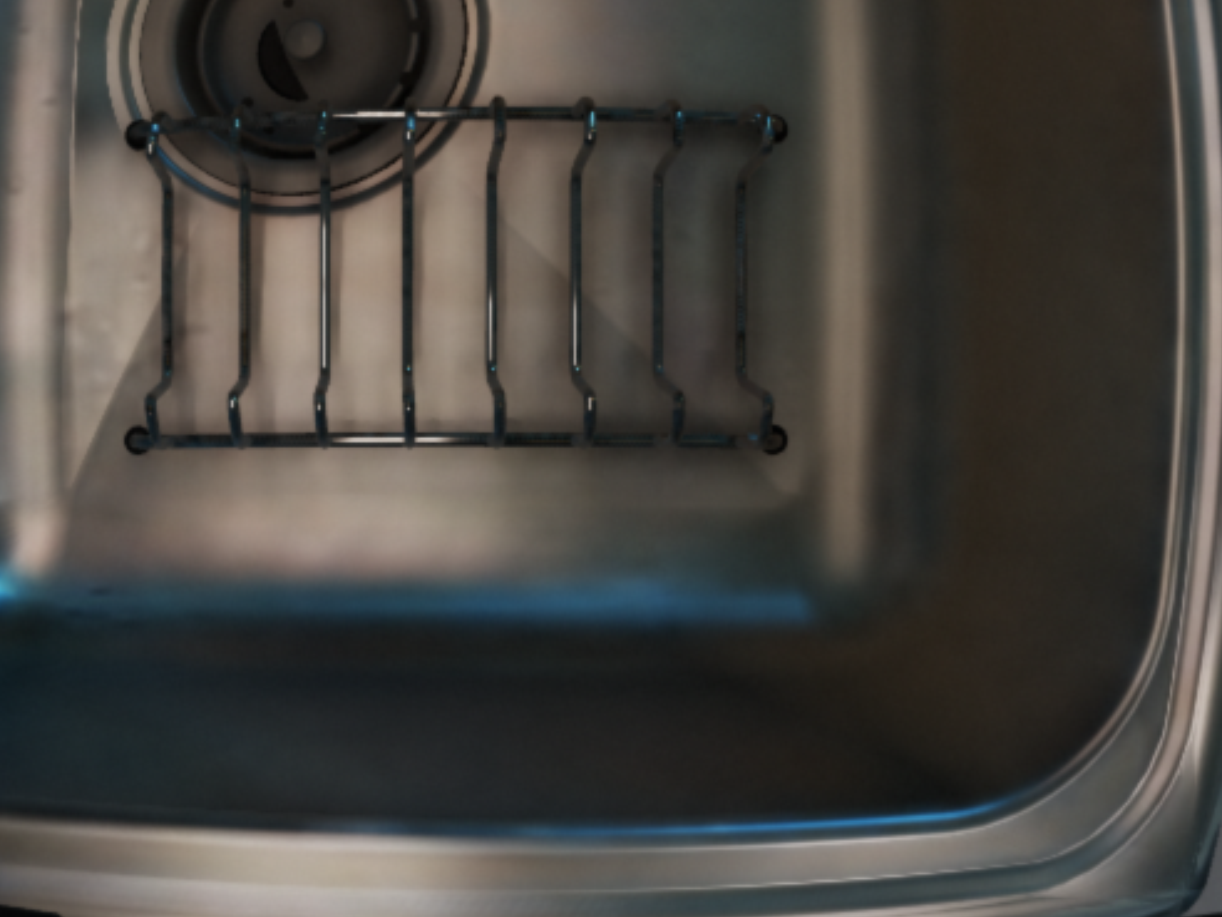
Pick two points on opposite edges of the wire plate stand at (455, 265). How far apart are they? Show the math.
True size: about 10.4 cm
Endpoints: (455, 107), (455, 446)
Size in pixels = 446 - 107 = 339 px
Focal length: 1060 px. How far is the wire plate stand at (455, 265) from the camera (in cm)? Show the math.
Depth = focal length * true size / size in pixels = 1060 * 10.4 / 339 = 32.5 cm
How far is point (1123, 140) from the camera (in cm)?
20.8
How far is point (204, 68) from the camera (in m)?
0.329
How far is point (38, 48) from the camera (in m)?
0.308
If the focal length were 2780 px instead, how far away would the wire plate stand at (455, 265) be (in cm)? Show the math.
Depth = focal length * true size / size in pixels = 2780 * 10.4 / 339 = 85.3 cm
